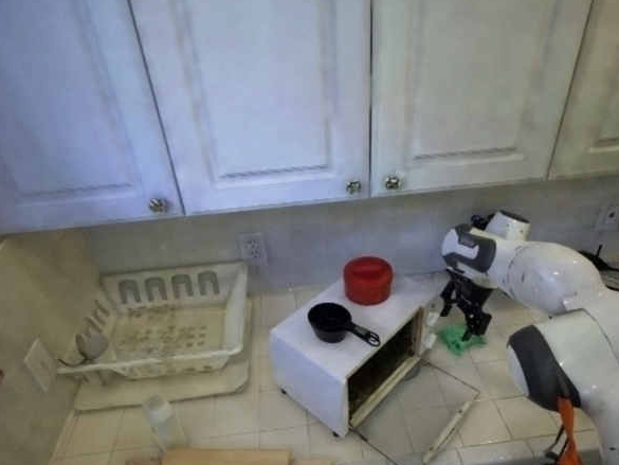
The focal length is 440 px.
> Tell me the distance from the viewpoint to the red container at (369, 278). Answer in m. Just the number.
1.05
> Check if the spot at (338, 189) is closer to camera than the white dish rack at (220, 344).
yes
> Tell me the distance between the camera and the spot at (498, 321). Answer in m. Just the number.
1.25
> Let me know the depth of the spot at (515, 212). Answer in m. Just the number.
1.34
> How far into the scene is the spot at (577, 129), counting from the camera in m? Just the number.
0.87
